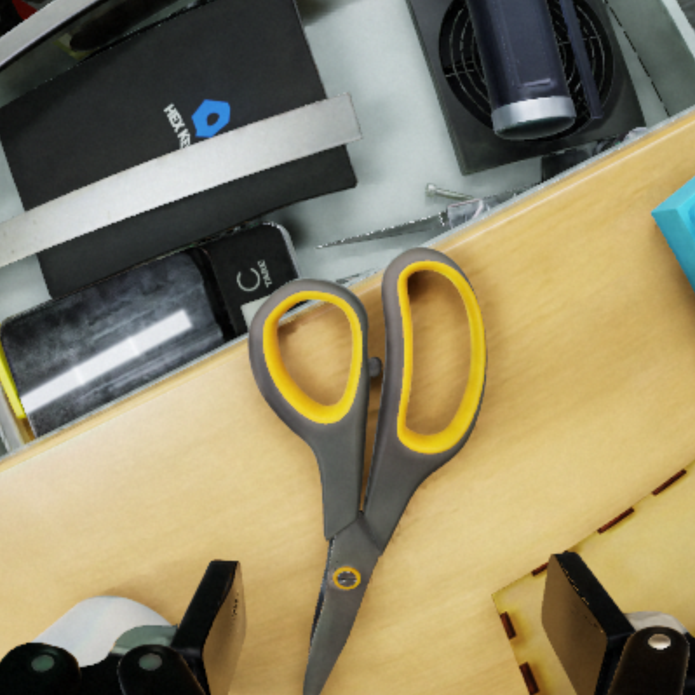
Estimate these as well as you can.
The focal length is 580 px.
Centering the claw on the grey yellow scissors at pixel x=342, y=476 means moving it 0.015 m to the left and 0.008 m up.
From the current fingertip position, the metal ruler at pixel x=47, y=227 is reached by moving 0.195 m to the left, 0.097 m up and 0.185 m forward.
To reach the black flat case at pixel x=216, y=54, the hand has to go left.
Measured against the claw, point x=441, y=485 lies right.
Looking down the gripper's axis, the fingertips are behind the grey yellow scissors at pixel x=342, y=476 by 0.050 m.
